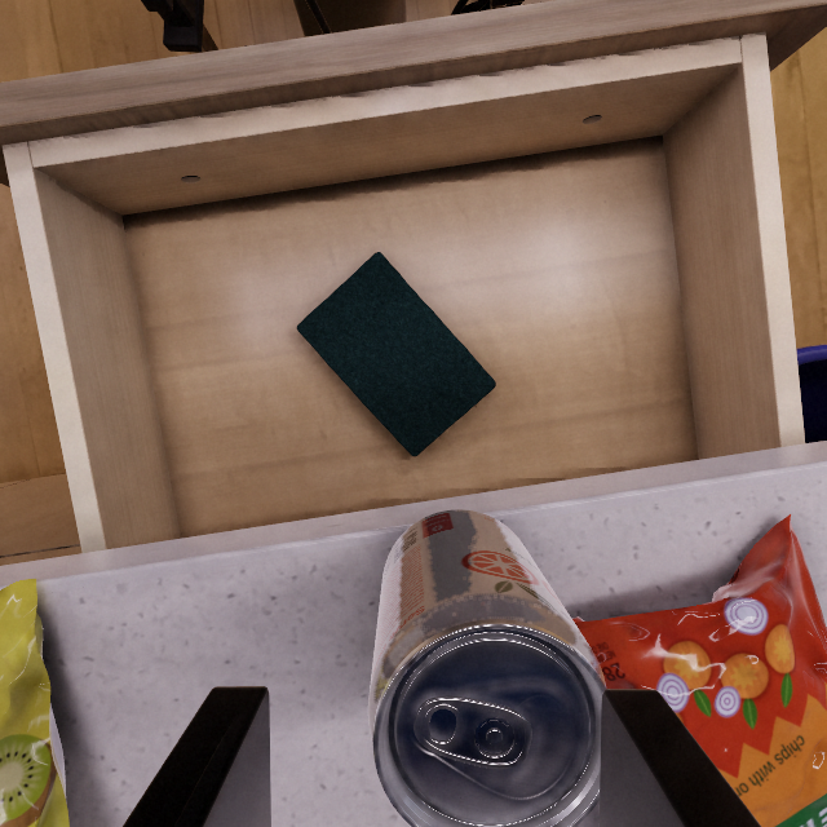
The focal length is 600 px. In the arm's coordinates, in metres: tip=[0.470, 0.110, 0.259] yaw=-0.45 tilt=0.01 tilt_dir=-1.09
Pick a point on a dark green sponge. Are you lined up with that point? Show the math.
Dark green sponge: pixel (367, 312)
Spot straight below the gripper: (412, 449)
Offset right in the picture ~ -0.027 m
Offset up in the picture ~ 0.084 m
Picture right, in the arm's axes = (cos(yaw), sin(yaw)) = (cos(-0.45), sin(-0.45)) = (0.900, -0.435)
Picture up, in the arm's axes = (-sin(yaw), cos(yaw)) = (0.435, 0.900)
Move = offset right * picture right + offset up * picture up = -0.027 * (0.900, -0.435) + 0.084 * (0.435, 0.900) = (0.012, 0.087) m
New position = tip + move = (0.470, 0.110) + (0.012, 0.087) = (0.482, 0.197) m
Distance to move = sqrt(0.012**2 + 0.087**2) = 0.088 m
Lined up (within 0.02 m)? 0.088 >= 0.02, so no
